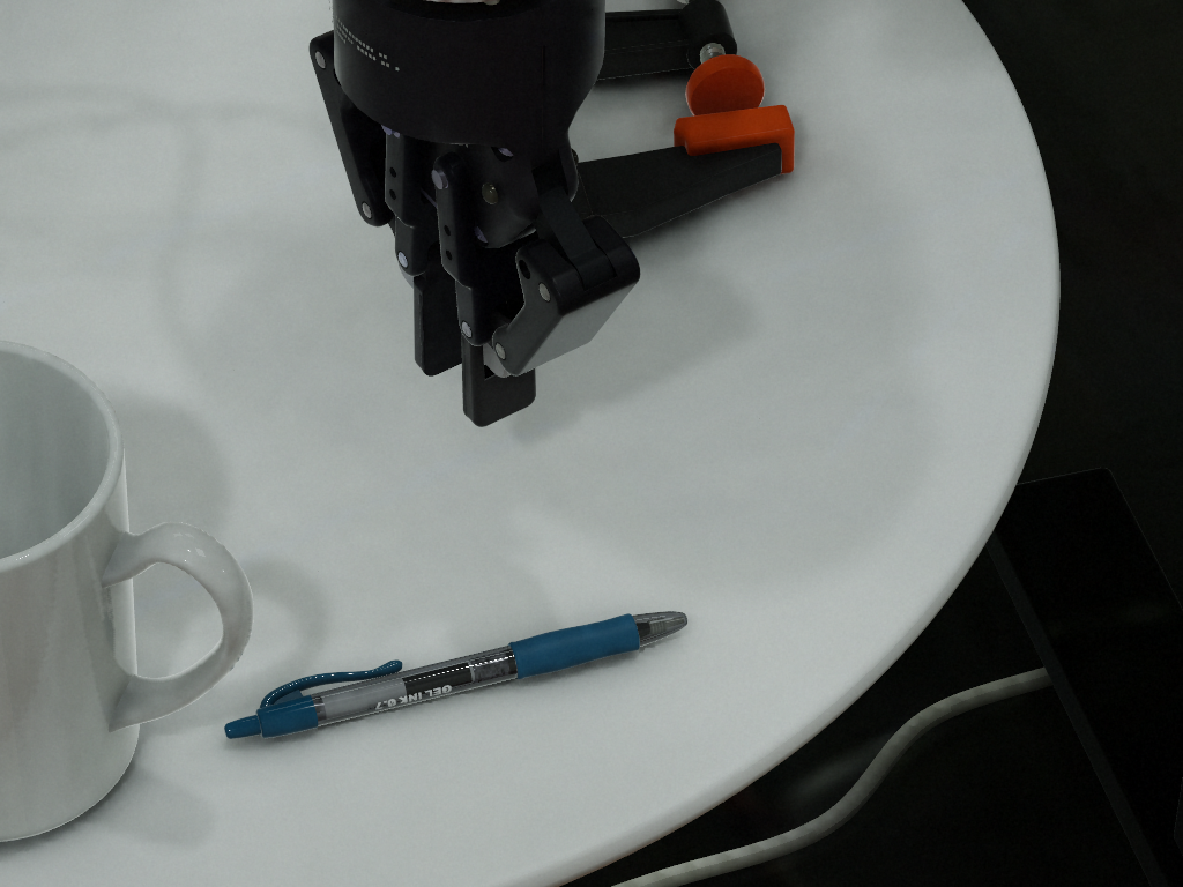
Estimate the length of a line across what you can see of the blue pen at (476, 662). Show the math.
Actual span: about 12.3 cm
Opposite edges: (232, 721), (636, 625)
Apparent span = sqrt((636 - 232)^2 + (721 - 625)^2) = 415 px
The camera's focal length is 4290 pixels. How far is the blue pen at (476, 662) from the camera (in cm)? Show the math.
Distance = focal length * actual span / apparent span = 4290 * 12.3 / 415 = 127.1 cm
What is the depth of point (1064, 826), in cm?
217.7
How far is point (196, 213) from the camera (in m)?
1.419
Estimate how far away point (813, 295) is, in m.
1.391
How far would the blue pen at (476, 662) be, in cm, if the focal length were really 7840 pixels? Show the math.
Distance = focal length * actual span / apparent span = 7840 * 12.3 / 415 = 232.4 cm
